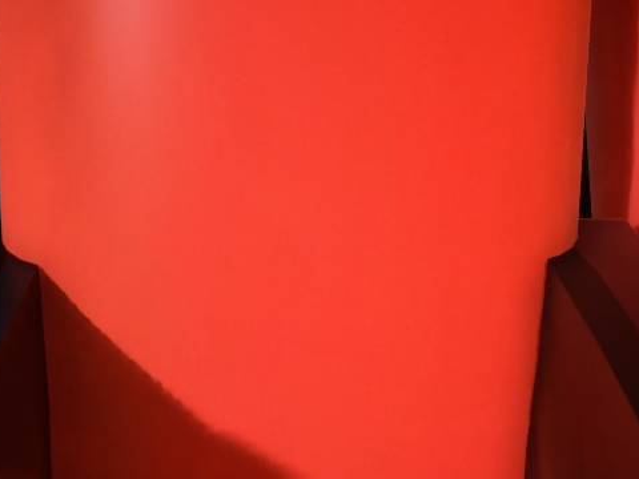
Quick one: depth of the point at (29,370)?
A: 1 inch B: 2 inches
B

